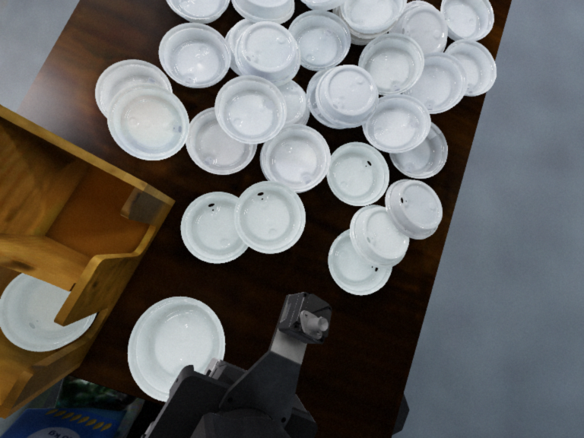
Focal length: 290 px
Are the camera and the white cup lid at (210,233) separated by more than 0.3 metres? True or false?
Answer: True
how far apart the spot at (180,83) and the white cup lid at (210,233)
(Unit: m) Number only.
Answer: 0.199
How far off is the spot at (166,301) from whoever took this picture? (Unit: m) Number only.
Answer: 0.282
